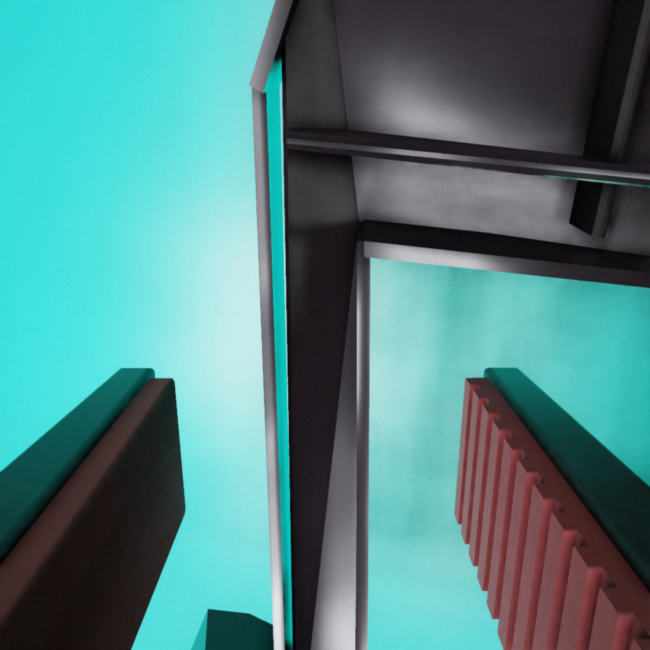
The depth of the spot at pixel (311, 217) is 61mm.
The depth of the spot at pixel (115, 382) is 68mm.
The depth of the spot at pixel (18, 273) is 136mm.
The depth of the spot at pixel (145, 18) is 106mm.
The depth of the spot at pixel (116, 94) is 113mm.
The depth of the spot at pixel (214, 390) is 133mm.
The spot at pixel (324, 126) appears at a camera distance of 59mm.
Between the spot at pixel (116, 94) and the spot at pixel (115, 382), the distance is 73mm.
